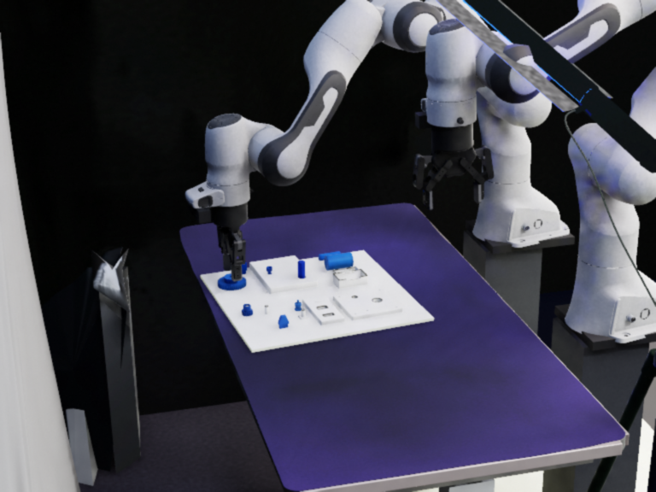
(1) Let me know the depth of the tall dark grey container at x=122, y=426.
Options: 3.51 m | 0.73 m | 1.60 m
Solution: 3.51 m
(2) How far off is the light stand at x=495, y=12 from the tall dark grey container at x=122, y=426?
Options: 1.87 m | 0.90 m
Solution: 1.87 m
(3) Guess how far the light stand at x=495, y=12 is from the lens.
Options: 6.89 m | 3.83 m | 2.13 m | 1.18 m
Solution: 2.13 m
(4) Work out how far the large blue cylinder at x=338, y=259 is from the camera's viewpoint.
Options: 2.71 m | 0.78 m | 1.45 m | 0.42 m
Solution: 2.71 m
(5) Which is closer: the white task board at x=324, y=293, point x=293, y=449?
Options: point x=293, y=449 | the white task board at x=324, y=293
Solution: point x=293, y=449
(6) depth from camera for point x=604, y=465
Options: 1.42 m | 0.91 m | 2.21 m | 0.58 m
Solution: 2.21 m
(7) Tell me the distance from the camera to point x=457, y=309.
Options: 6.73 m | 2.55 m | 4.14 m
Solution: 2.55 m
